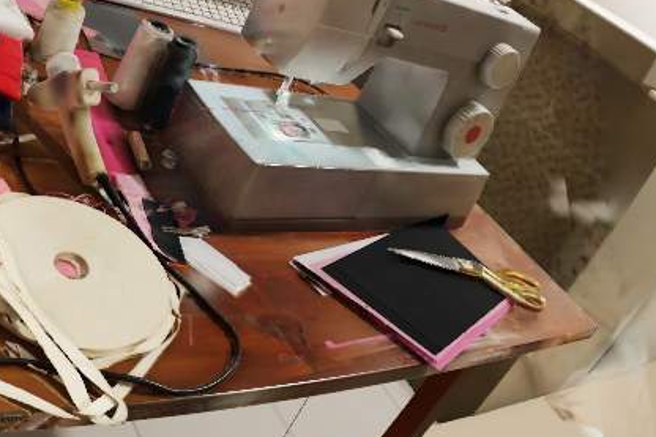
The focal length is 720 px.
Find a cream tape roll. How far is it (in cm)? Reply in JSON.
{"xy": [90, 325], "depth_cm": 52.2}
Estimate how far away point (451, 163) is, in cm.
90.8
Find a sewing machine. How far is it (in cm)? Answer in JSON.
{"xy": [390, 19], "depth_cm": 72.7}
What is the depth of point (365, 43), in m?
0.73
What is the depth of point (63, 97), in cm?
69.4
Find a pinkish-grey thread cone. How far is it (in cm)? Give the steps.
Position in the image: (130, 78)
Edges: (118, 107), (160, 20)
Size in pixels = √((160 − 118)² + (107 − 20)²) = 97 px
True size ≈ 11.8 cm
Distance = focal length × true size / size in pixels = 720 × 11.8 / 97 = 87.6 cm
